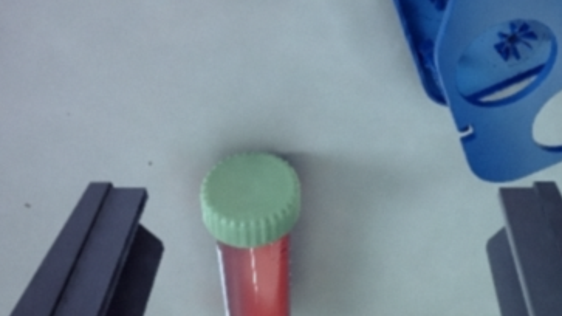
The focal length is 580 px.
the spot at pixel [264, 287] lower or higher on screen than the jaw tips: lower
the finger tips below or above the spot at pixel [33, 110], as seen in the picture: below
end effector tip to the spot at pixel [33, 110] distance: 0.104 m
